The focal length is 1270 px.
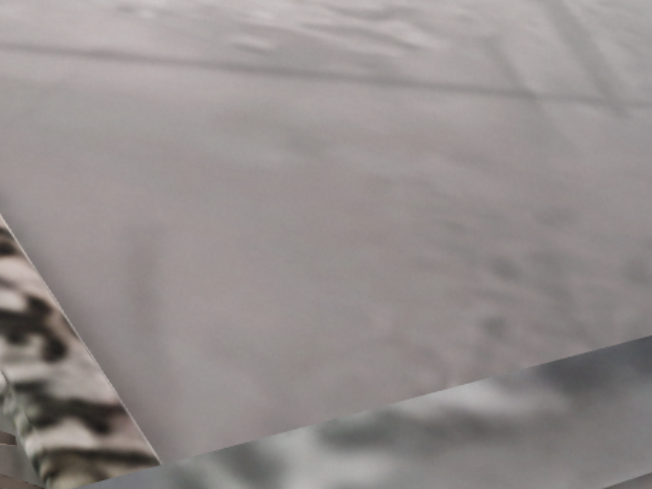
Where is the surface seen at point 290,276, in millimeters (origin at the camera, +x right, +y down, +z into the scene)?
(-5, 5, 196)

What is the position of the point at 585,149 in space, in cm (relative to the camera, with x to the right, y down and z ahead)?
(4.9, -1.8, 24.9)

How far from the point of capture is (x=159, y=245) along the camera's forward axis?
19.5 cm

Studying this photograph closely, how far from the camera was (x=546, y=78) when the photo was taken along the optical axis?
27.1cm

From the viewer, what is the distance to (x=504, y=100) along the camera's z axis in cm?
25.9

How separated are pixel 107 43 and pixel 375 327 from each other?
0.090 meters

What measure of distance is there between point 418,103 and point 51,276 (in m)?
0.094

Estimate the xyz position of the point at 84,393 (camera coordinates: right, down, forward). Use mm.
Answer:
(-25, 15, 129)

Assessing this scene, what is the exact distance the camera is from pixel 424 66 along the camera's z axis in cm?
26.5

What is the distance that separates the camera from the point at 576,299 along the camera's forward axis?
0.680 ft

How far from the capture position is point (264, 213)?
20.8cm

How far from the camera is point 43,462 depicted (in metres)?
0.121

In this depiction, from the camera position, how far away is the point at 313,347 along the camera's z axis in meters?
0.183

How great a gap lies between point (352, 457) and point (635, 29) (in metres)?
0.256

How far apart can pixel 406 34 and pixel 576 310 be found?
92 mm

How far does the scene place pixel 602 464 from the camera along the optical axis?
0.219 ft
